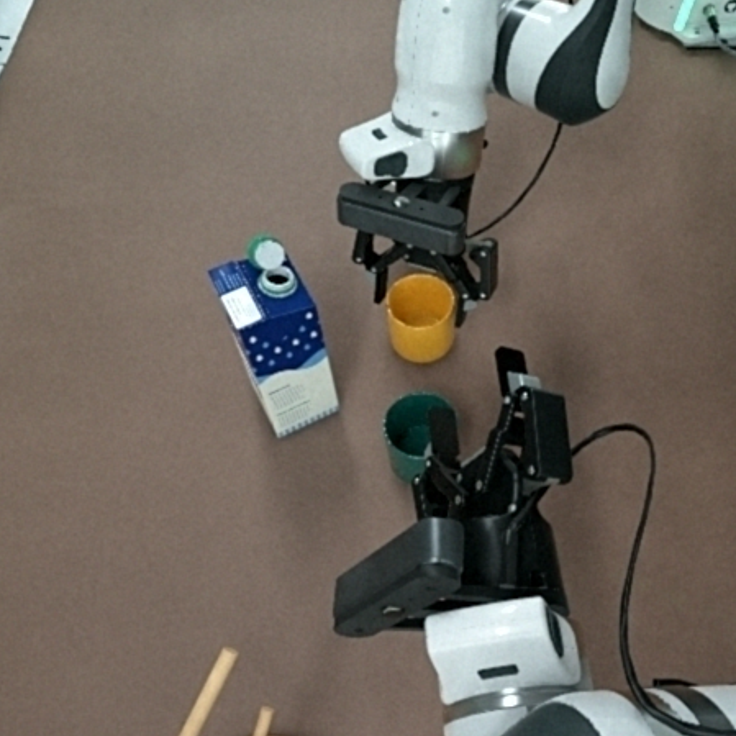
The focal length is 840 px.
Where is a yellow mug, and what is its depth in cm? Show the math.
Pixel: (413, 331)
Edges: (420, 273), (420, 361)
Size in the image = 361 - 273 = 88 px
True size ≈ 9.6 cm
Distance = focal length × true size / size in the image = 840 × 9.6 / 88 = 91.6 cm
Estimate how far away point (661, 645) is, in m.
0.758
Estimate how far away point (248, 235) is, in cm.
103.8
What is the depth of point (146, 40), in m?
1.261
